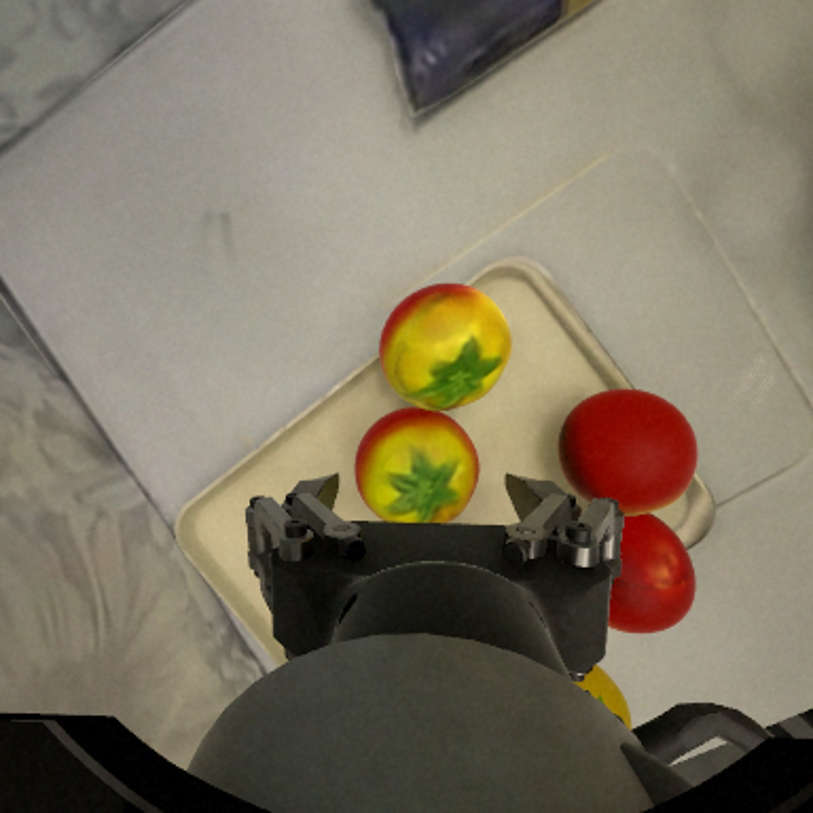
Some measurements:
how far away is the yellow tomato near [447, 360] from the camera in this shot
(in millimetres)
Its depth is about 221 millimetres.
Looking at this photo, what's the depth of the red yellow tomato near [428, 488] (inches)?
The depth is 9.3 inches.
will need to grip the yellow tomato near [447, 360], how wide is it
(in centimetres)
7.1 centimetres wide.
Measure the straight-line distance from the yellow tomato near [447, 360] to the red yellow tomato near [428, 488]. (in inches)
About 2.7 inches, straight-line.
